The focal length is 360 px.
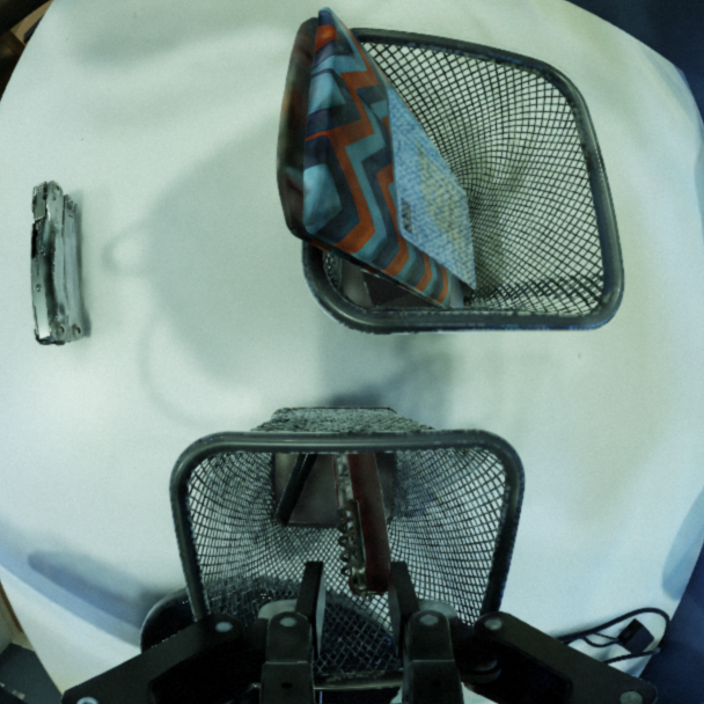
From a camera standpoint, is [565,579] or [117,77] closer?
[117,77]

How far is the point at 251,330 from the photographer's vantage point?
0.190 metres

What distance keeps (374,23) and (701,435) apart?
0.460 metres

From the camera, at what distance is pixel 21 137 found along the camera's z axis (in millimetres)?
164

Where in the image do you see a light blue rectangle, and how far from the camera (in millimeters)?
[439,190], 132 millimeters

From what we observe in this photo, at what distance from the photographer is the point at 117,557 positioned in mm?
184

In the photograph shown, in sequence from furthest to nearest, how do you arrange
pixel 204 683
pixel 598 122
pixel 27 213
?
pixel 598 122 > pixel 27 213 > pixel 204 683

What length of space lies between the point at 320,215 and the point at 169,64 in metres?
0.240

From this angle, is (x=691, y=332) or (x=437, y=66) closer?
(x=437, y=66)

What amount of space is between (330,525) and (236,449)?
5.29 inches

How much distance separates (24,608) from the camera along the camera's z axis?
17.3cm

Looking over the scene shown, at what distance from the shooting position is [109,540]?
7.22 inches

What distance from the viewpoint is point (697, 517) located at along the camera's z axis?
0.241 m

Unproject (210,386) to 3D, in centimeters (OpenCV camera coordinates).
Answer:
(-7.8, 1.9, 18.9)

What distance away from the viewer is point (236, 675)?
7.2 cm

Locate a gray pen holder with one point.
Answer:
[293,438]

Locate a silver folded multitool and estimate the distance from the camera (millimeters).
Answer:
(52, 217), 148 millimeters

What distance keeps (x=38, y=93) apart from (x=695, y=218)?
599 mm

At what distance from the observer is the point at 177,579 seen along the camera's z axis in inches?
7.44

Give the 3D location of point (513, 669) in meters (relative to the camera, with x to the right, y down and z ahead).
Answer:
(0.047, 0.092, 0.070)
